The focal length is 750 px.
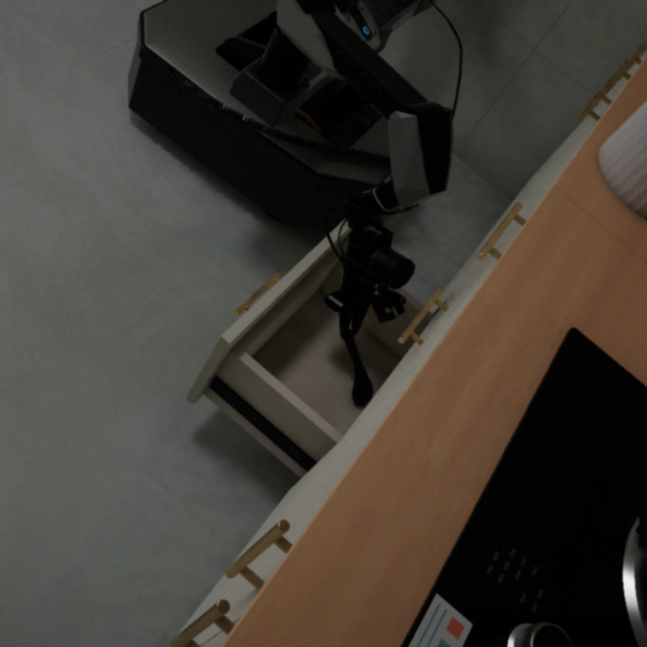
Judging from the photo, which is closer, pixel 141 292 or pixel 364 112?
pixel 141 292

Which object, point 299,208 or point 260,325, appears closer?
point 260,325

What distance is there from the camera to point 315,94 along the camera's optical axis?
160.8 centimetres

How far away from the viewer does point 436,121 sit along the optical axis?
1.094 metres

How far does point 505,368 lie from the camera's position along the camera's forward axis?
2.293 feet

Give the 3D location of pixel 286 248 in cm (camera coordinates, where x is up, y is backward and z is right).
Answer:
(17.4, -175.0, -8.7)

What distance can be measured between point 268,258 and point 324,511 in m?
1.208

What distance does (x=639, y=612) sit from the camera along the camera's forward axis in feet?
1.957

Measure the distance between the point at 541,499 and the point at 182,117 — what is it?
1.294 meters

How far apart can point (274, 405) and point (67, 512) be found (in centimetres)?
38.6

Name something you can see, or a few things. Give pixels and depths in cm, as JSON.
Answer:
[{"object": "black utensil", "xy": [361, 398], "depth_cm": 139.8}]

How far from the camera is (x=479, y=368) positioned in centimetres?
68.5

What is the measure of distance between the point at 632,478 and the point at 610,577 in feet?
0.351

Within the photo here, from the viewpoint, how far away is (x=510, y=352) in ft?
2.339

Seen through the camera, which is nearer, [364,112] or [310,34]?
[310,34]

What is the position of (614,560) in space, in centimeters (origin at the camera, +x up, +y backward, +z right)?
(-19.7, -62.3, 24.1)

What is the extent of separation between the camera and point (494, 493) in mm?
610

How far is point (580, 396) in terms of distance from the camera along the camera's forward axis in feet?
2.332
